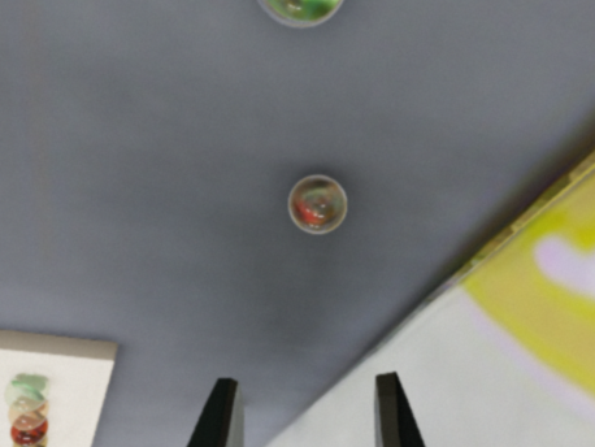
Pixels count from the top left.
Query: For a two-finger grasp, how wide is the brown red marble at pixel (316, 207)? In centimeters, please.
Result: Approximately 1.3 centimeters.
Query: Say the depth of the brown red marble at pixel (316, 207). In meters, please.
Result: About 0.111 meters.
